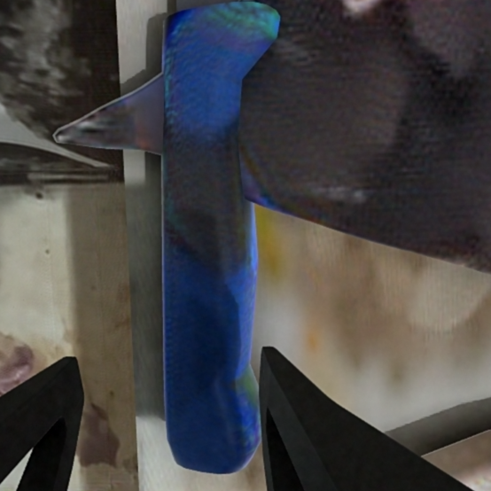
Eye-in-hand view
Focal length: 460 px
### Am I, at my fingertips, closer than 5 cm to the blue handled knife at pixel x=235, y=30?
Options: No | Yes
No

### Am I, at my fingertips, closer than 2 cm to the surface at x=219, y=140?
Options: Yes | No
No

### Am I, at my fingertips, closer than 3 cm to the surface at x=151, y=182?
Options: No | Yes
No

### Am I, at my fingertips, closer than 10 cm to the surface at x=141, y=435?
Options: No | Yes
Yes

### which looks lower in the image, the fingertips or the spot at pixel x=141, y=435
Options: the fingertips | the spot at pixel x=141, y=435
the spot at pixel x=141, y=435

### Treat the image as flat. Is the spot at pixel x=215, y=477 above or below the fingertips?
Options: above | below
below

